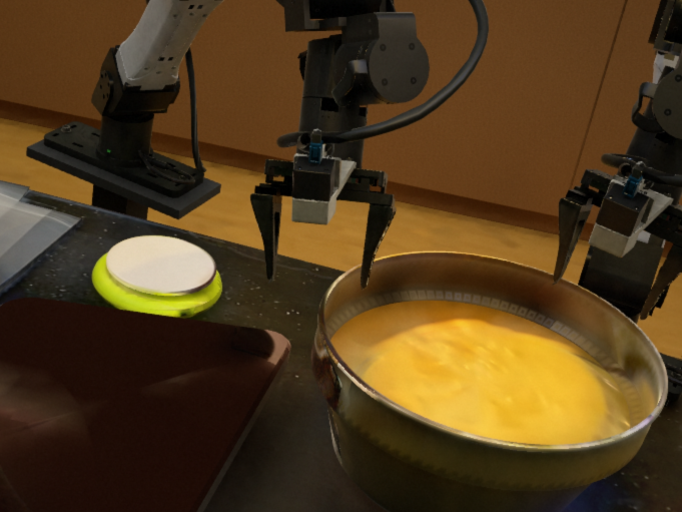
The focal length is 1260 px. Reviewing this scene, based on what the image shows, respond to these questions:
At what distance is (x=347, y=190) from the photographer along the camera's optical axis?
105.0 cm

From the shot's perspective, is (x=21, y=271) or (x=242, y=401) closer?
(x=242, y=401)

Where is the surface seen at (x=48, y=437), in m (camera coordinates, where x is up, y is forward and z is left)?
(-0.146, 1.018, 0.236)

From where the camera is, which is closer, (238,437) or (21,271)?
(238,437)

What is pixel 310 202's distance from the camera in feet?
3.22

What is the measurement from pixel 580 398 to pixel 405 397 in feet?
0.54

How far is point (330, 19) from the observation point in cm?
103.2

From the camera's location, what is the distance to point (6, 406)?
1042mm

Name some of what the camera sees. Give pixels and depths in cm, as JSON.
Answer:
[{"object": "green white disc", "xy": [132, 265], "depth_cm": 132.2}, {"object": "round metal container", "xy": [508, 386], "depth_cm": 112.7}]

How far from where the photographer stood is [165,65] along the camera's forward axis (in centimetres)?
141.2

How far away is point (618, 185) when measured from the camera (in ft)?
3.25

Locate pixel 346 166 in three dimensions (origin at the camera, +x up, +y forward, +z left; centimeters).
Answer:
(7.3, 103.6, -0.4)

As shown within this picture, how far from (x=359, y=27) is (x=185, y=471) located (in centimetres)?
38.1

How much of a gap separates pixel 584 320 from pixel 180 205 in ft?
1.72

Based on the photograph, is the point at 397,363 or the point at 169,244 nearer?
the point at 397,363

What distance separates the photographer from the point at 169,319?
3.917 feet

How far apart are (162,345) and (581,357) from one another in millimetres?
392

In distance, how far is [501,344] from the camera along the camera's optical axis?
1.19 meters
